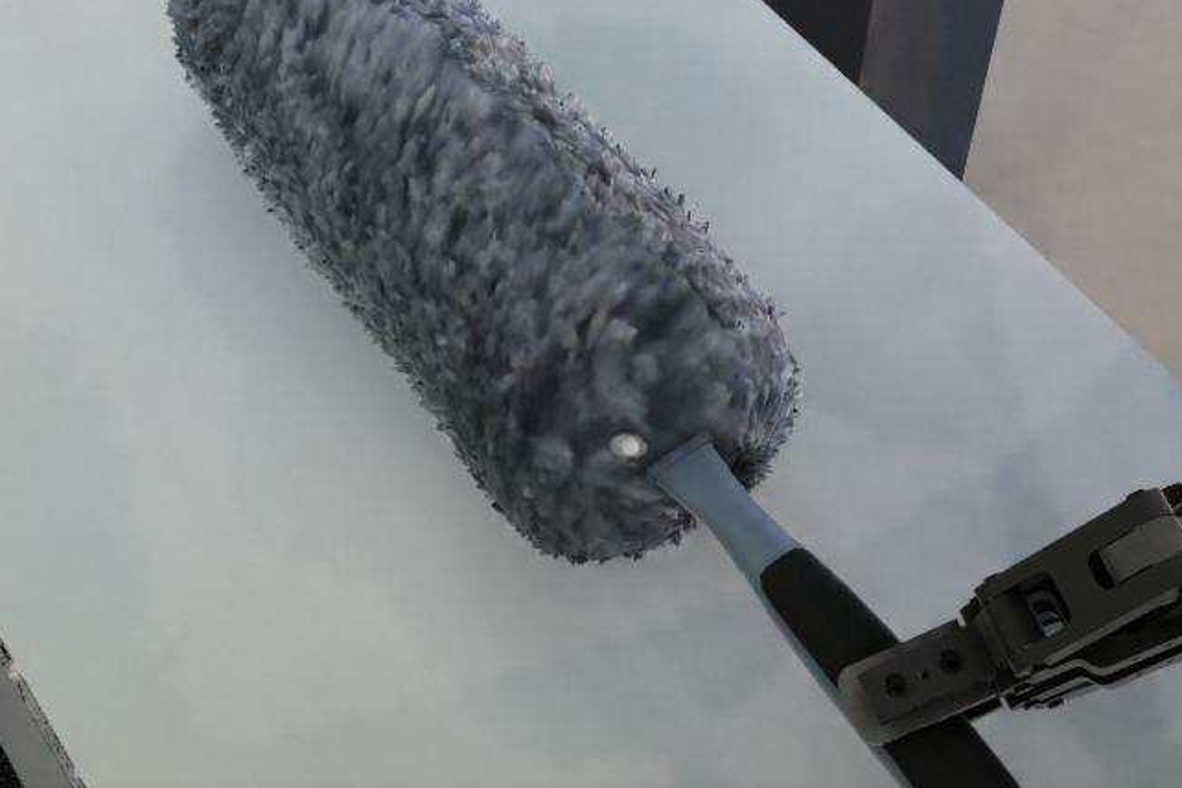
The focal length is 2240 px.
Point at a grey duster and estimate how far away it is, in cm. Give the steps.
Position in the image: (602, 374)
Edges: (467, 467), (732, 259)
Span in pixels = sqrt((732 - 467)**2 + (467 - 259)**2) = 337 px
Actual span ~ 10.8 cm
Distance = focal length * actual span / span in pixels = 2240 * 10.8 / 337 = 71.8 cm
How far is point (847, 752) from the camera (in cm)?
70.7
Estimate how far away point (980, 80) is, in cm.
175.1
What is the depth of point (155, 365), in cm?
82.6
